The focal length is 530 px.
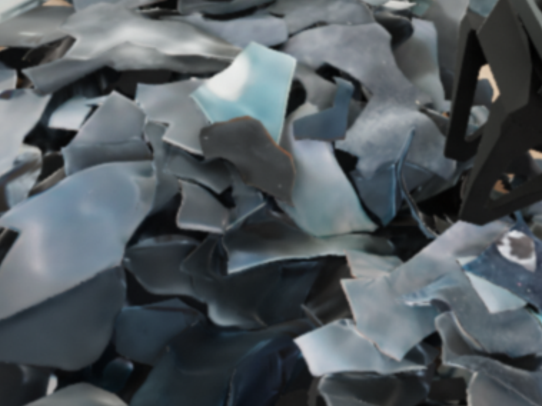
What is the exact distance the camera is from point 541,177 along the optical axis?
0.806 ft

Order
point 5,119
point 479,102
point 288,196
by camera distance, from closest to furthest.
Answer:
1. point 288,196
2. point 5,119
3. point 479,102

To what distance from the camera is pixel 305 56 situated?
428mm

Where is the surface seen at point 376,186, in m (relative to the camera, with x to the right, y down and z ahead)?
(0.077, -0.012, 0.378)

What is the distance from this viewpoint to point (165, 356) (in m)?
0.317

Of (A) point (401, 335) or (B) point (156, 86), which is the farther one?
(B) point (156, 86)

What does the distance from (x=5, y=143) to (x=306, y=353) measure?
0.275 m

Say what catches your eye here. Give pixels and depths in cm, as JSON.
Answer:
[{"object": "irregular scrap", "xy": [228, 136], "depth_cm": 36.5}]

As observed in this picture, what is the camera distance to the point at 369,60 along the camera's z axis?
0.415 metres

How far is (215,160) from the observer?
1.194ft

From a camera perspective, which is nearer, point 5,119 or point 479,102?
point 5,119

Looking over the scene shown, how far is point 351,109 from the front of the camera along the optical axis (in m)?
0.396

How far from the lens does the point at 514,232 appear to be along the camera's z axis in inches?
12.74

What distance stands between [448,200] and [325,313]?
0.516 feet

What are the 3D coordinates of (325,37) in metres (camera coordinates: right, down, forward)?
(0.044, -0.130, 0.428)

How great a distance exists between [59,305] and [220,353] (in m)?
0.098

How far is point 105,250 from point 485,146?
221mm

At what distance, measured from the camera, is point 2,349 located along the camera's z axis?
1.005 feet
